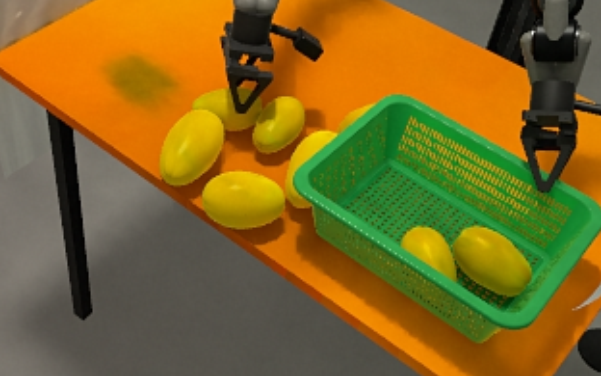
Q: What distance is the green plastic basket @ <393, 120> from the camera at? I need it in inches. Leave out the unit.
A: 47.7
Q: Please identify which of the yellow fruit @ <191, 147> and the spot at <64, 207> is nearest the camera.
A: yellow fruit @ <191, 147>
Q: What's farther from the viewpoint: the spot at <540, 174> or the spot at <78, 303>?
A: spot at <78, 303>
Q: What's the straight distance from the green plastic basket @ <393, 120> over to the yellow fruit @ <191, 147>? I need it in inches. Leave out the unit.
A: 11.8
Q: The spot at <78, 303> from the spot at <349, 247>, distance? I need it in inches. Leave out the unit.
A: 36.3
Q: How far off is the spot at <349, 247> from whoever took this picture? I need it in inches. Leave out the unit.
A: 43.5
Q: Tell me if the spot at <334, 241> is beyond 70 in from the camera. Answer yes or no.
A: No.
